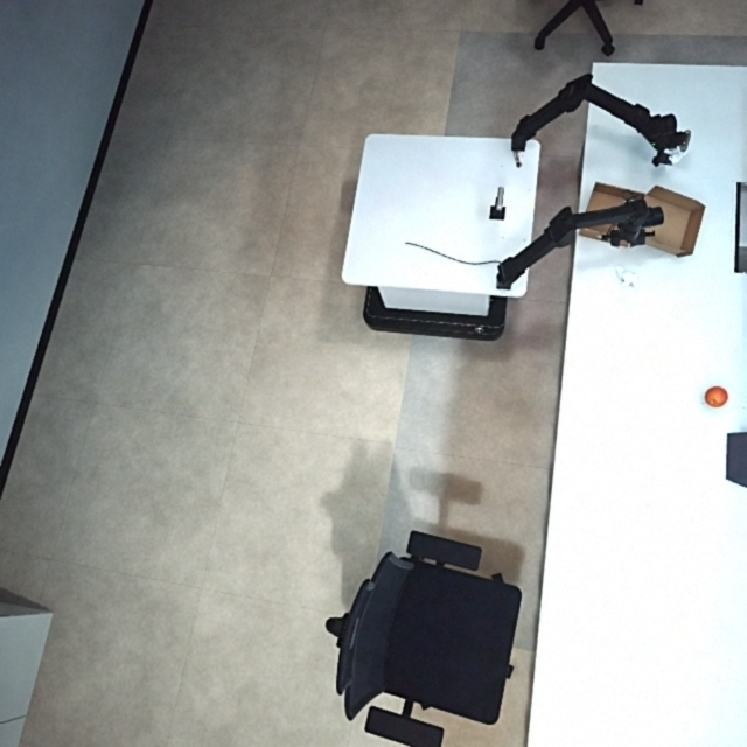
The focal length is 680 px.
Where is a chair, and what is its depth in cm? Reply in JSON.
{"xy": [393, 641], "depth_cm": 252.0}
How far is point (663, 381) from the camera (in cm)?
239.3
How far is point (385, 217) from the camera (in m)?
2.745
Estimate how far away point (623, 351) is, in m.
2.444
